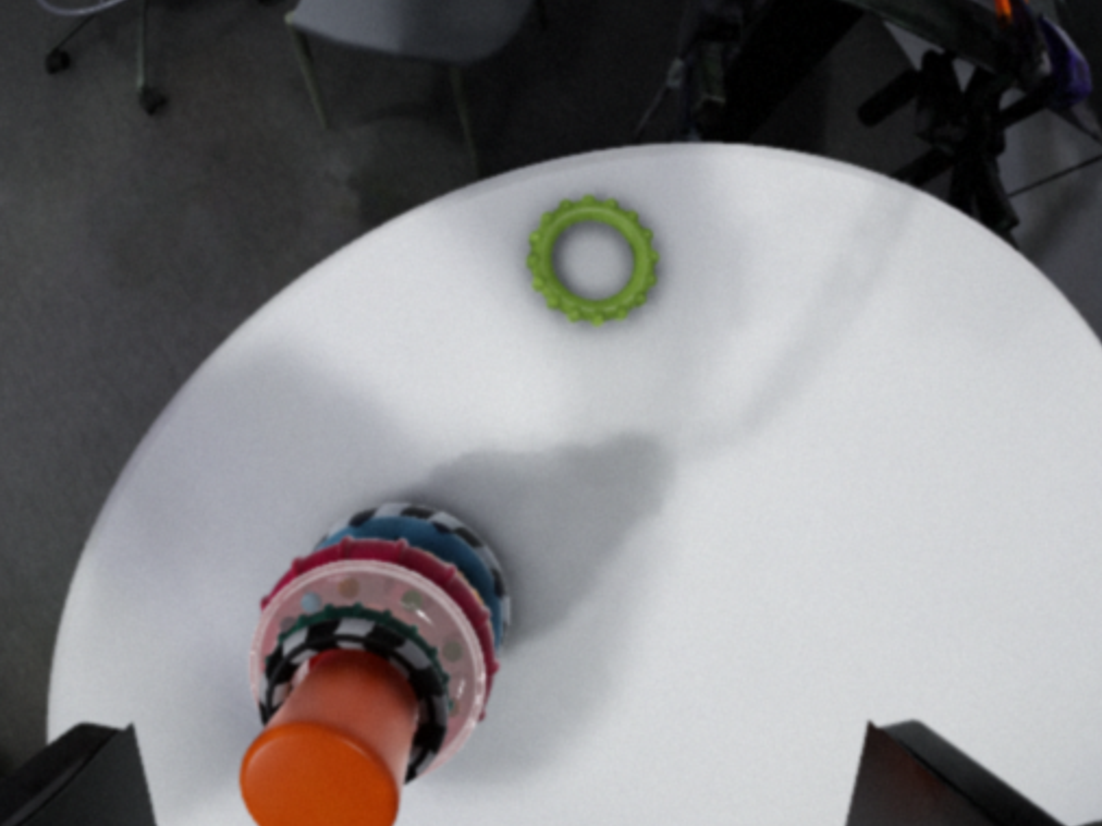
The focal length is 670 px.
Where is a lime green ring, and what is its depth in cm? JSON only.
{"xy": [571, 310], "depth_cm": 31.8}
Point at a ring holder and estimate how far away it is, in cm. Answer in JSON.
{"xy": [316, 752], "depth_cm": 14.4}
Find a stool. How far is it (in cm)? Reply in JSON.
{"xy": [471, 5], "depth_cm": 91.8}
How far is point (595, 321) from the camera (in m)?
0.319
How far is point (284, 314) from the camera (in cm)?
33.0
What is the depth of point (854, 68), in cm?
136.1
